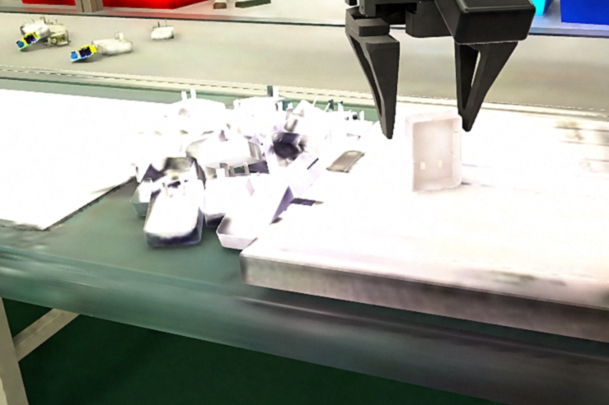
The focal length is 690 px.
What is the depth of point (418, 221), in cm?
44.6
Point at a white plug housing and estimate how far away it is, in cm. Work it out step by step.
Pixel: (429, 132)
Edges: (433, 112), (433, 189)
Size in pixels = 189 - 112 = 77 px
Real size ≈ 5.6 cm
Depth = focal length * real size / size in pixels = 690 * 5.6 / 77 = 50.2 cm
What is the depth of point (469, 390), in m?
0.38
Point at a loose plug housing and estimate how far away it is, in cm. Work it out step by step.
Pixel: (234, 132)
Edges: (226, 125), (259, 125)
Size in pixels = 259 - 226 = 33 px
Real size ≈ 3.2 cm
Depth = focal length * real size / size in pixels = 690 * 3.2 / 33 = 66.9 cm
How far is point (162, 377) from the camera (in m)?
1.49
